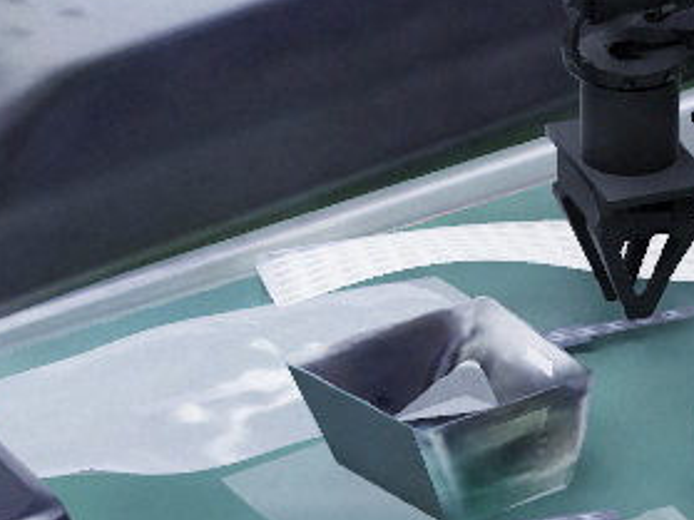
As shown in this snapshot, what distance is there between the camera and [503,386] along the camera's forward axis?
3070 millimetres

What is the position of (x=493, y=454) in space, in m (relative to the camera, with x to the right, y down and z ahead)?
(0.080, 0.106, 2.970)

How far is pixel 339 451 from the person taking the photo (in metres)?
3.02

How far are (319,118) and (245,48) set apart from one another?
7.5cm

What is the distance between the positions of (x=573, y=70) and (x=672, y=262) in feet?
0.45

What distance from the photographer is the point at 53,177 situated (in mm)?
3176

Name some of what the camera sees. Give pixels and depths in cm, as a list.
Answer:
- dark grey label strip (560, 337): 313.9 cm
- white sticker sheet (289, 267): 321.7 cm
- small open box (466, 483): 295.9 cm

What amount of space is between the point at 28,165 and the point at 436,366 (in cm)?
27.8

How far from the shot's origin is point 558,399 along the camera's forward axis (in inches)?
118.07

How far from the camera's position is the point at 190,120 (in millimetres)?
3225

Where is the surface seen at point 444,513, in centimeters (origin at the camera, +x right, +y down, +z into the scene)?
(5.3, 13.9, 296.5)

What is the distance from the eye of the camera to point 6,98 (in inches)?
124.38

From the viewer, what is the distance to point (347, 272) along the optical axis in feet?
10.42

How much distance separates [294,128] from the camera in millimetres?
3272
